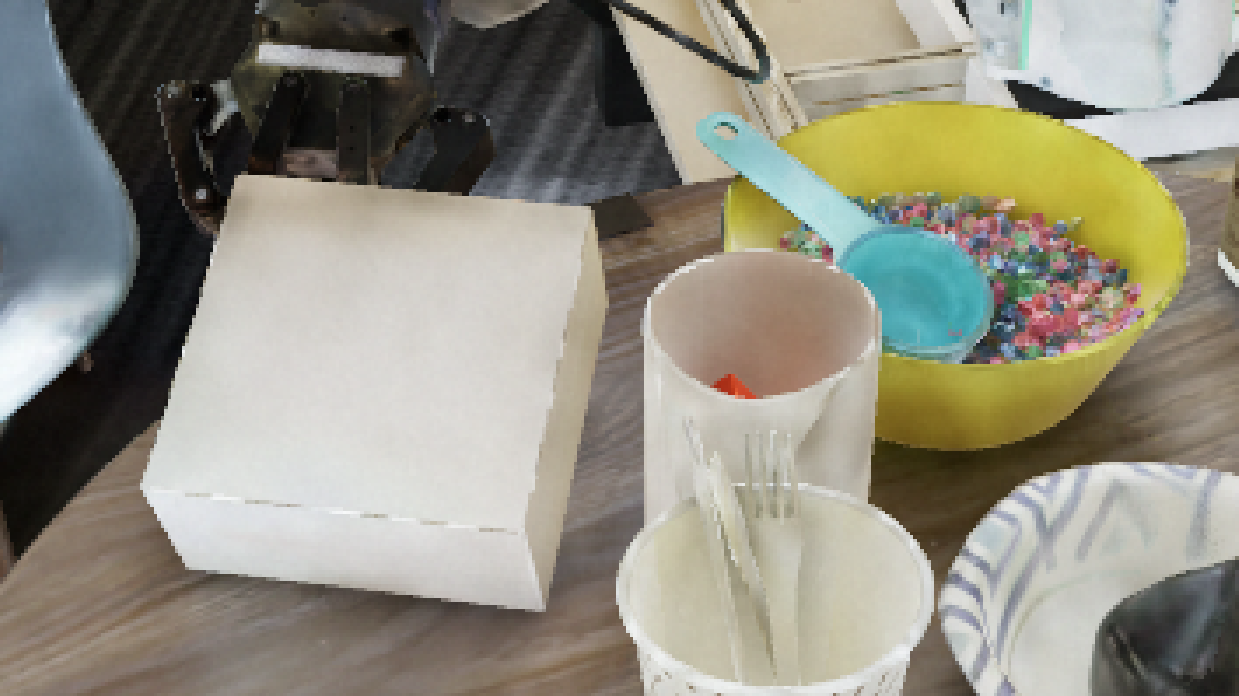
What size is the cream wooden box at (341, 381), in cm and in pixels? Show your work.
True size ≈ 14.2 cm
Edge pixels: (178, 362), (584, 411)
Size in pixels = √((584 - 178)² + (411 - 362)²) = 409 px
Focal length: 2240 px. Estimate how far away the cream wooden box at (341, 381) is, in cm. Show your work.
Depth = focal length · true size / size in pixels = 2240 · 14.2 / 409 = 77.8 cm
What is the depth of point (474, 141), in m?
0.877
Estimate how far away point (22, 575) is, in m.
0.804
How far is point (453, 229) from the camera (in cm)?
79.4
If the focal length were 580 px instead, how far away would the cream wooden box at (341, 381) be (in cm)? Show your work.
Depth = focal length · true size / size in pixels = 580 · 14.2 / 409 = 20.1 cm
